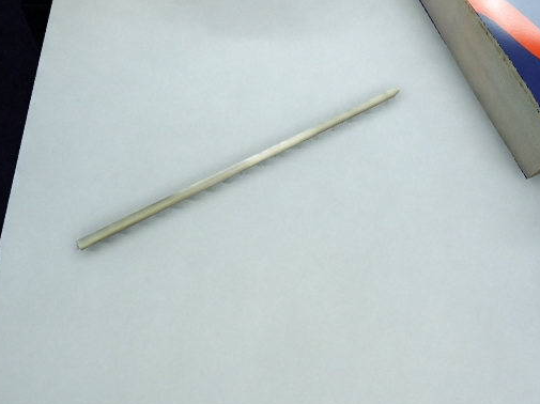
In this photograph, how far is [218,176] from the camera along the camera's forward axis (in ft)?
1.486

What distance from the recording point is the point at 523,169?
0.464 metres

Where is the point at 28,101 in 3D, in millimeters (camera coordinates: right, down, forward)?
(-403, -170, 1337)

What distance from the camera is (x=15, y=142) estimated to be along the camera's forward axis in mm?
1305

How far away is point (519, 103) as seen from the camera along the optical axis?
0.448 metres

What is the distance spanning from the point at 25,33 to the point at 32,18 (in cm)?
48.2

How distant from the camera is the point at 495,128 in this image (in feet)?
1.564

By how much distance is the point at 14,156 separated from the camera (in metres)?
1.294

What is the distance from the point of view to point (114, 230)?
0.438 m

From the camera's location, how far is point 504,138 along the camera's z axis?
0.472m

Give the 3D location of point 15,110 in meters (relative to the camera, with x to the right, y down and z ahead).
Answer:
(-0.422, -0.152, 1.329)
